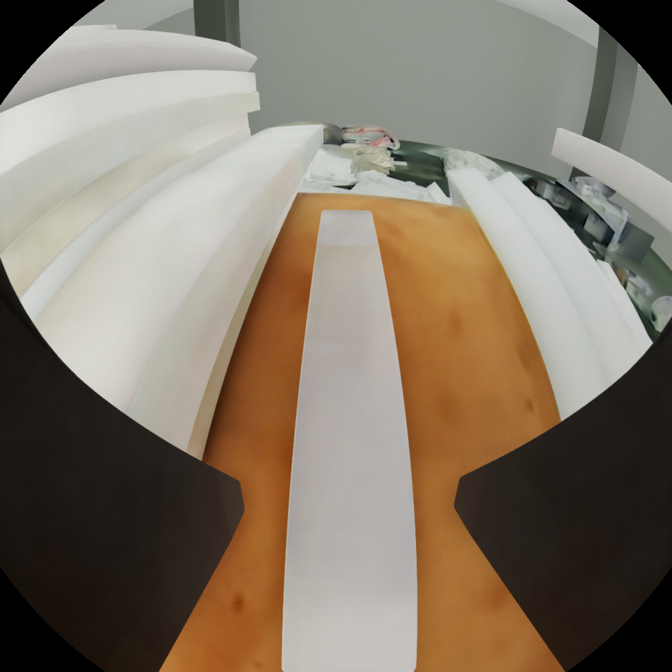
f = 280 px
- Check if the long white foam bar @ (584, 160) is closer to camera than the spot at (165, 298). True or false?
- false
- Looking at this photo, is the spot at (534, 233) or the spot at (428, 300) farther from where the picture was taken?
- the spot at (534, 233)
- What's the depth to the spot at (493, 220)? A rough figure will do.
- around 25 centimeters
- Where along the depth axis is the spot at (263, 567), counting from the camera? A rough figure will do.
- around 8 centimeters
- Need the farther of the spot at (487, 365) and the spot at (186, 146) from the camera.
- the spot at (186, 146)
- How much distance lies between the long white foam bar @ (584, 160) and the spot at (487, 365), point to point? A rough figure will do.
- around 38 centimeters
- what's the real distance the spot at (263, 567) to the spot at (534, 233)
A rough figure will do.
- around 37 centimeters
